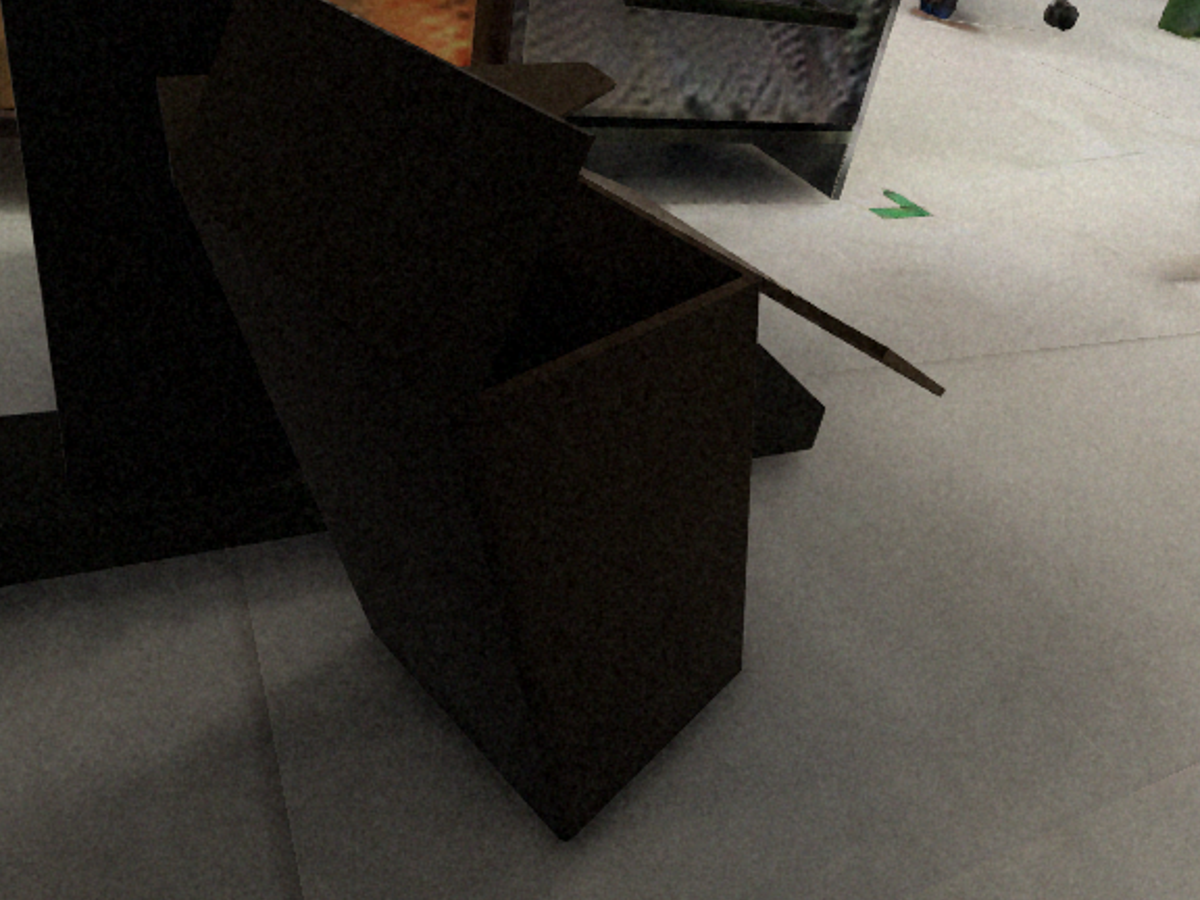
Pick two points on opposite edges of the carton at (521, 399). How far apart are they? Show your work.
Physical span: about 23.9 cm
Opposite edges: (175, 75), (743, 606)
Apparent span = sqrt((743 - 175)^2 + (606 - 75)^2) = 778 px
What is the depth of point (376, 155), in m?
0.190
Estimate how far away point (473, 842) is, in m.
0.311
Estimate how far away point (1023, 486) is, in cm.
55.8
